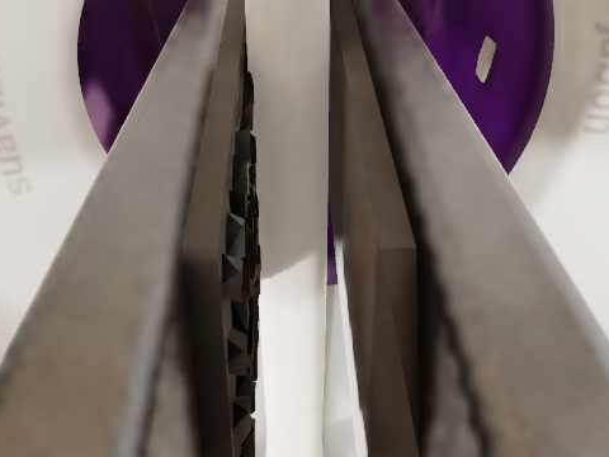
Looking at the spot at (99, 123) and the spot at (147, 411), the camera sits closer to the spot at (147, 411).
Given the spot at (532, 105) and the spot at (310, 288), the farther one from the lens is the spot at (532, 105).
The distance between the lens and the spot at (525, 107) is 10.9 cm.
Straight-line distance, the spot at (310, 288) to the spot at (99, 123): 5.4 cm.
